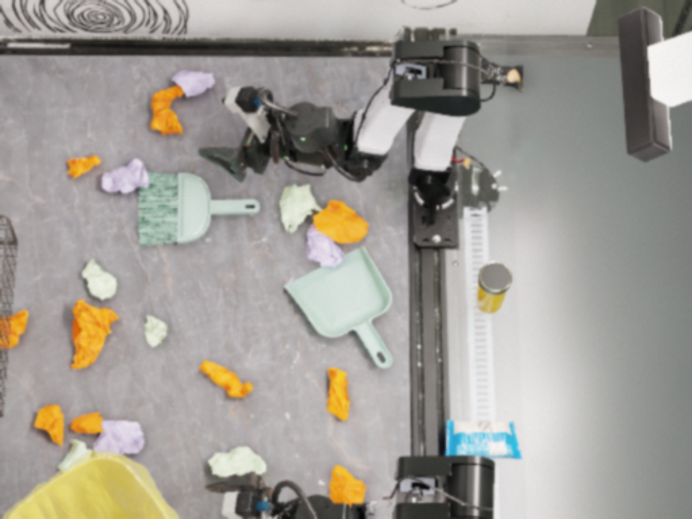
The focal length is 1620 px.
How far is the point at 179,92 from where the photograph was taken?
8.790 feet

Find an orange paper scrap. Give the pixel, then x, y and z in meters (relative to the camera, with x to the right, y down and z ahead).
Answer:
(337,399), at (-0.013, 0.215, 2.480)

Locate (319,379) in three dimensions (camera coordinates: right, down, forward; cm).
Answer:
(-4.1, 18.6, 250.7)

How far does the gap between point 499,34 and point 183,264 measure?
27.03 inches

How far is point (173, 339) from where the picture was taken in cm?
252.6

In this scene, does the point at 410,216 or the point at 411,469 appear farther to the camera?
the point at 410,216

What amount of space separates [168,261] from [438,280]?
433 millimetres

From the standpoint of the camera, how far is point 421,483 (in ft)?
6.791

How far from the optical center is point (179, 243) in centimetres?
259.1

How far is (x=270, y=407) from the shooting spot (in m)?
2.487

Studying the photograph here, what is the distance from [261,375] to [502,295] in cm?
39.2

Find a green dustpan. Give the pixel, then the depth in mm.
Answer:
(341, 306), 2553 mm

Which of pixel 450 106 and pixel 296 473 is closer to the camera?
pixel 450 106

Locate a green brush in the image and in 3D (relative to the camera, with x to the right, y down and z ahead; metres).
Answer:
(198,202), at (-0.239, -0.093, 2.609)

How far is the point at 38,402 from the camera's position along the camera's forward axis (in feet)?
8.138

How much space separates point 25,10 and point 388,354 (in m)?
0.857

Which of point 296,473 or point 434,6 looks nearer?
point 296,473

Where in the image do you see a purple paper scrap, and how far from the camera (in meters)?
(198, 79), 2.689 meters

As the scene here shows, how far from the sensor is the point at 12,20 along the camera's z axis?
2.748m

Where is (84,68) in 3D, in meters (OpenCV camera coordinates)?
(-0.439, -0.321, 2.714)

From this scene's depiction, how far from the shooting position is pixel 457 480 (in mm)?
2032
